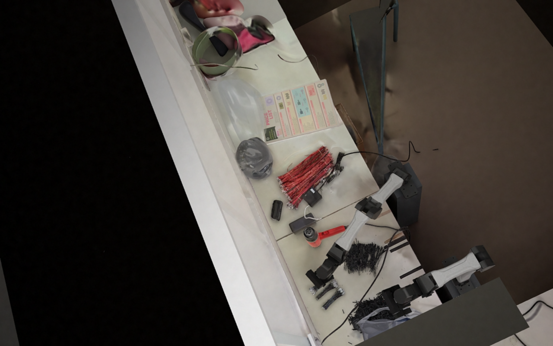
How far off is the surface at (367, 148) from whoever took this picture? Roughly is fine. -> I'd estimate 3.6 meters.
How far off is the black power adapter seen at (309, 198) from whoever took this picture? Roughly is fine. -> I'd estimate 2.7 meters.
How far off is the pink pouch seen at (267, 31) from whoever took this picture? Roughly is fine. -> I'd estimate 3.1 meters.
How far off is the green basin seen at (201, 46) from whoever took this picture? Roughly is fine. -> I'd estimate 3.2 meters.
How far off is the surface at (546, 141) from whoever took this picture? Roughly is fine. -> I'd estimate 3.3 meters.
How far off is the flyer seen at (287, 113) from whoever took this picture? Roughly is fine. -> I'd estimate 2.9 meters.
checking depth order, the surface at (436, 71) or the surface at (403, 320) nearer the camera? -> Looks like the surface at (403, 320).
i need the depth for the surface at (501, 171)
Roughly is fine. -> 3.3 meters, roughly.
